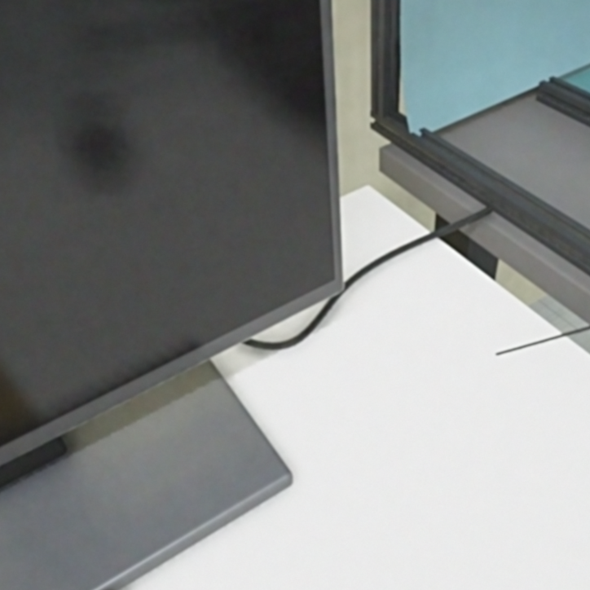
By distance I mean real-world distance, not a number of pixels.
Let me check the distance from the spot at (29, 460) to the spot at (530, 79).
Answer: 0.550m
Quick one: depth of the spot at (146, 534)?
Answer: 0.339m
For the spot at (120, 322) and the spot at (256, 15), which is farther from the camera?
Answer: The spot at (120, 322)
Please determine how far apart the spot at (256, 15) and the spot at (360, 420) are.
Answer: 0.236m
